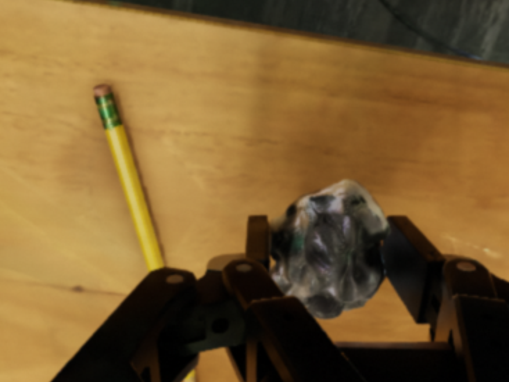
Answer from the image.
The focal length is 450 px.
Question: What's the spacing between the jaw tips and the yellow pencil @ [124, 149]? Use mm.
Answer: The straight-line distance between the gripper tips and the yellow pencil @ [124, 149] is 100 mm.

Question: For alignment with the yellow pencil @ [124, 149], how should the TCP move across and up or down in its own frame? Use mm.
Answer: To line the gripper up with the yellow pencil @ [124, 149] in its own frame, it should move 85 mm left and 19 mm up.

